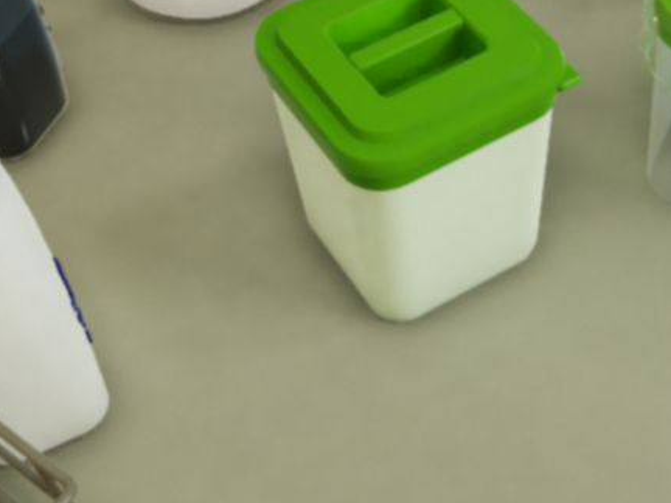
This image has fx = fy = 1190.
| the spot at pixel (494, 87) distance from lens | 316 mm |
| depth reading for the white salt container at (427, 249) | 346 mm |
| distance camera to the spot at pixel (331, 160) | 324 mm |
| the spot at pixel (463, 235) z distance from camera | 351 mm |
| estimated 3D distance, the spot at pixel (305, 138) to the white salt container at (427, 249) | 48 mm |
